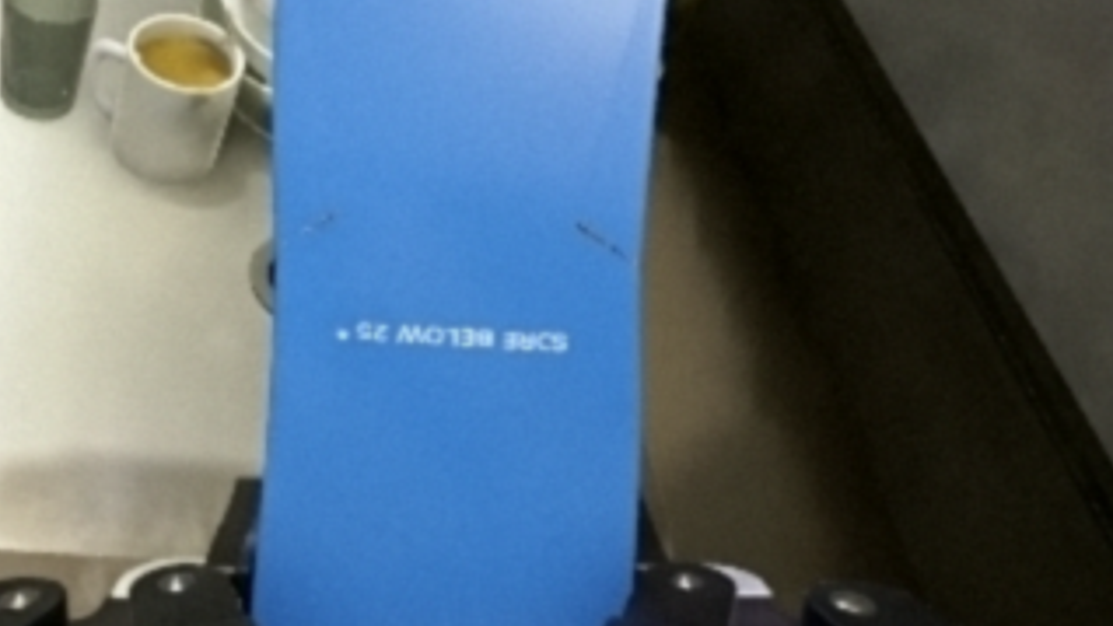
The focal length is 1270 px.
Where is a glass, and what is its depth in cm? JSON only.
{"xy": [36, 64], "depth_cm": 92.8}
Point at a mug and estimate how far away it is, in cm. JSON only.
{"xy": [162, 82], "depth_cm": 89.8}
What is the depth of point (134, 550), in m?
0.75
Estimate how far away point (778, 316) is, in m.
0.73
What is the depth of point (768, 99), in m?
0.81
